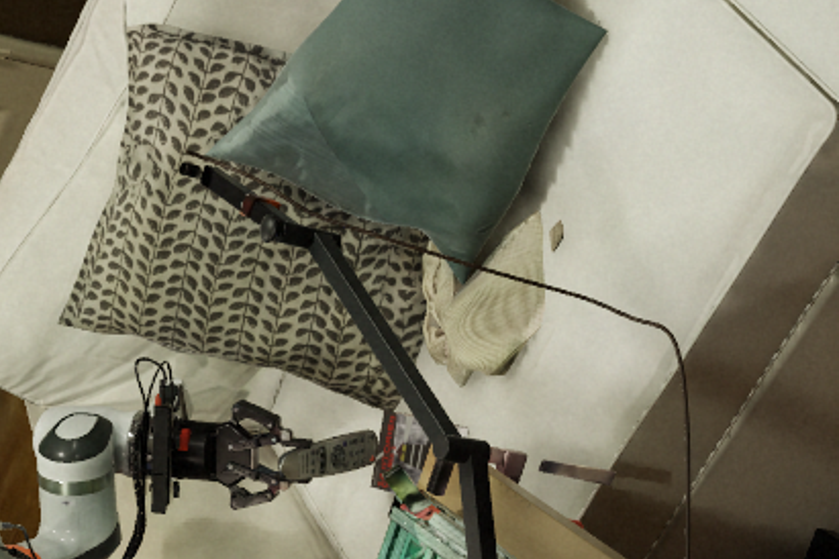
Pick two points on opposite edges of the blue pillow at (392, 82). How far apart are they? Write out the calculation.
True span ~ 31.1 cm
Endpoints: (308, 35), (532, 160)
Span in pixels = sqrt((532 - 308)**2 + (160 - 35)**2) = 257 px
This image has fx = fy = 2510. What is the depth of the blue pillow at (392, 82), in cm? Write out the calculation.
Depth = focal length * true span / span in pixels = 2510 * 31.1 / 257 = 303.7 cm
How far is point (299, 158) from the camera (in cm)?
304.0
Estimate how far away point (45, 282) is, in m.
3.433
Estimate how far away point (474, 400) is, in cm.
313.7
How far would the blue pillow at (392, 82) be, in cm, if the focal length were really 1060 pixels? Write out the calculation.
Depth = focal length * true span / span in pixels = 1060 * 31.1 / 257 = 128.3 cm
